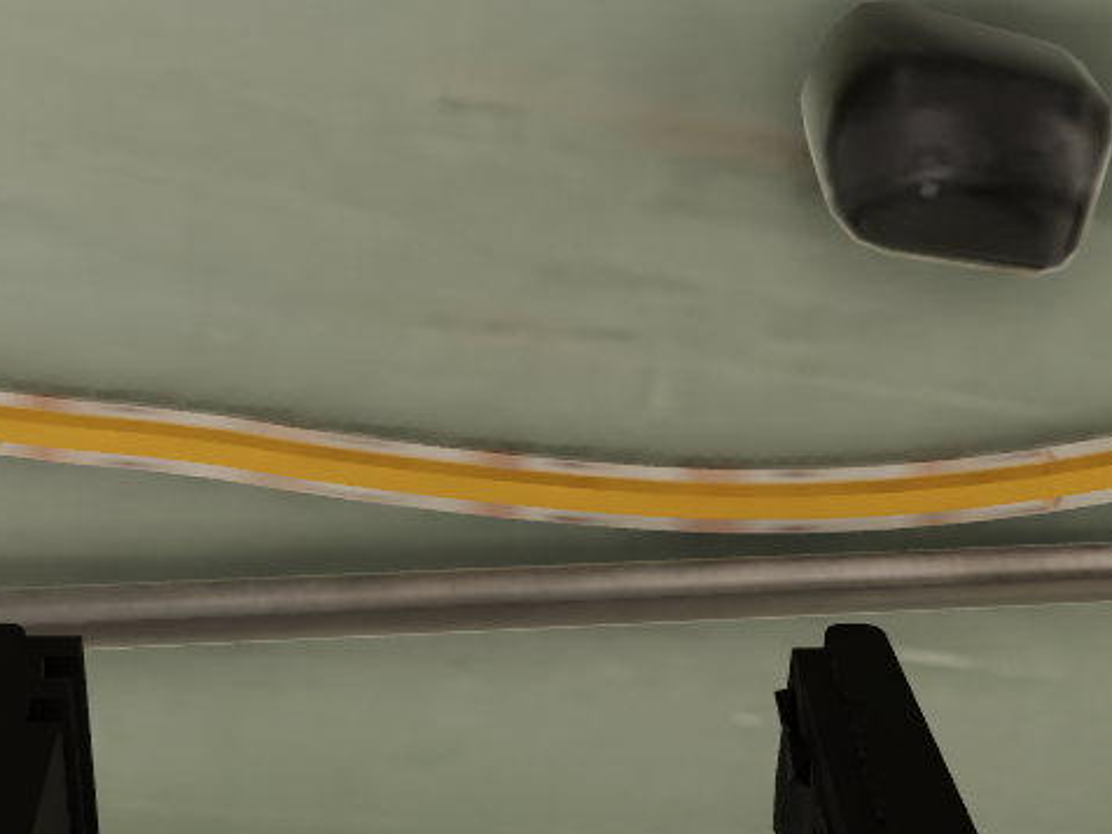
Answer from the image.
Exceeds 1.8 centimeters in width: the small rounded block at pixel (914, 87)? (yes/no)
yes
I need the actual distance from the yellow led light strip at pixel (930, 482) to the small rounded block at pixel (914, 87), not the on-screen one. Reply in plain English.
approx 5.1 centimeters
